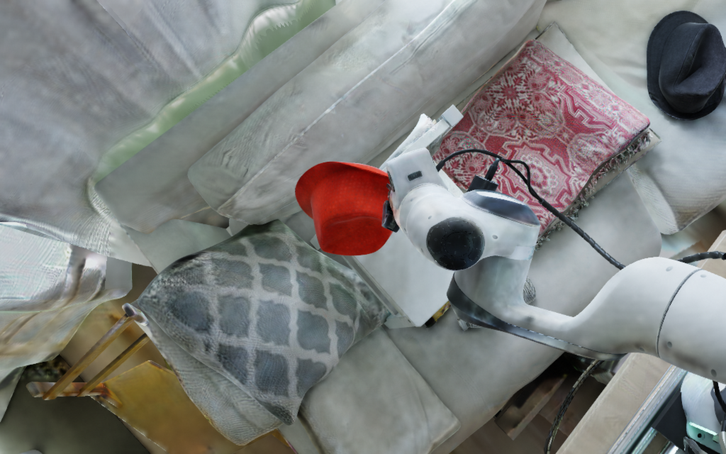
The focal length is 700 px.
How far do you reckon the spot at pixel x=528, y=120 is from the spot at pixel x=169, y=89? In m, please. No need to be exact. Answer in JSON. Answer: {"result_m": 0.8}
Depth estimate for the spot at pixel x=510, y=97, please. In m, please. No need to be exact. Answer in JSON. Answer: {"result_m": 1.7}
Is the grey patterned pillow near x=292, y=301 further away from the camera than the spot at pixel x=6, y=9? Answer in JSON. Answer: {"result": true}
